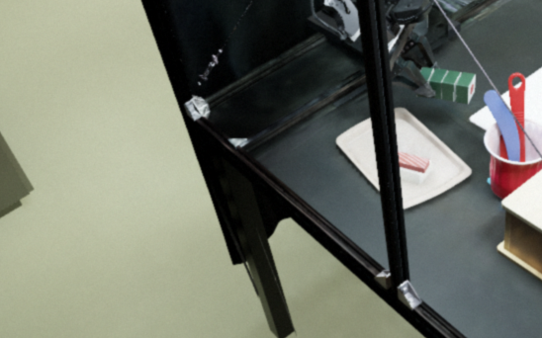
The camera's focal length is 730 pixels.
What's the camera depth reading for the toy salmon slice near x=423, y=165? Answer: Around 1198 millimeters
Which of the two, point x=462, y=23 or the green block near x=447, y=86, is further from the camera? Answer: Point x=462, y=23
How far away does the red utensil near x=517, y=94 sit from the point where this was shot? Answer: Around 1115 millimeters
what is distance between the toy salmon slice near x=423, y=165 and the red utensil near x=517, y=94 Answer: Around 186 millimeters
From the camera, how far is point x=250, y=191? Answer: Around 1576 millimeters
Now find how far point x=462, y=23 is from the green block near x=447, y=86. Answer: Around 379 millimeters
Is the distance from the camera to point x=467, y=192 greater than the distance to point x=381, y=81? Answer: Yes
